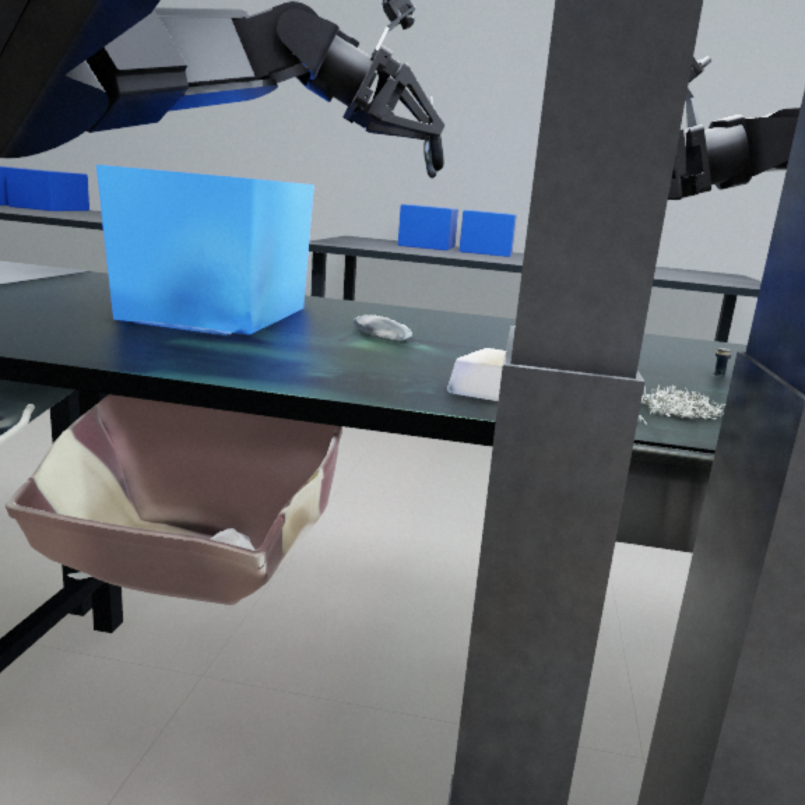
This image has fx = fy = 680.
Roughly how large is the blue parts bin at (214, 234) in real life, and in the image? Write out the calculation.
Real size ≈ 28.0 cm
Edges: (105, 244), (307, 263)
Apparent size = √((307 - 105)² + (263 - 244)²) = 203 px
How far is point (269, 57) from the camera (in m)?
0.704
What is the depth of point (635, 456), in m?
0.578
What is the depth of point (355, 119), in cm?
78.0
